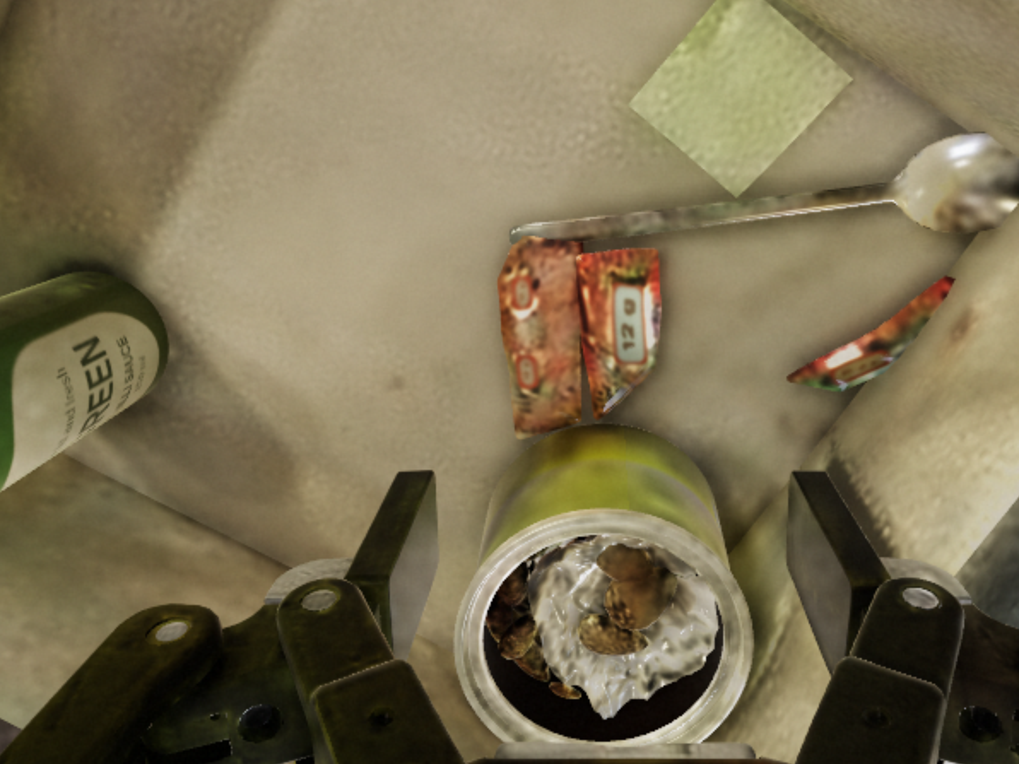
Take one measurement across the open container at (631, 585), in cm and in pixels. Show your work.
Real size ~ 7.5 cm
Opposite edges: (473, 578), (741, 591)
Apparent size = sqrt((741 - 473)**2 + (591 - 578)**2) = 268 px
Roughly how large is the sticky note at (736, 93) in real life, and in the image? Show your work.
Real size ~ 5.1 cm
Opposite edges: (686, 153), (794, 26)
Apparent size = sqrt((794 - 686)**2 + (153 - 26)**2) = 167 px
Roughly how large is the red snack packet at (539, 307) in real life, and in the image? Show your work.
Real size ~ 7.0 cm
Opposite edges: (538, 433), (540, 237)
Apparent size = sqrt((540 - 538)**2 + (433 - 237)**2) = 196 px
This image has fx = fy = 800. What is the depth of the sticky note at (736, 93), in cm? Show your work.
Distance = focal length * real size / apparent size = 800 * 5.1 / 167 = 24.4 cm
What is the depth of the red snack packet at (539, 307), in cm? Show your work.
Distance = focal length * real size / apparent size = 800 * 7.0 / 196 = 28.6 cm
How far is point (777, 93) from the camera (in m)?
0.252
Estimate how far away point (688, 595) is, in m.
0.250
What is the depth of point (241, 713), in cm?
10.7
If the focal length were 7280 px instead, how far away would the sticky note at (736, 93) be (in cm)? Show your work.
Distance = focal length * real size / apparent size = 7280 * 5.1 / 167 = 222.3 cm
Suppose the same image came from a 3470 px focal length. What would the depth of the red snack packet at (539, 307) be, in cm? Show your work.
Distance = focal length * real size / apparent size = 3470 * 7.0 / 196 = 123.9 cm
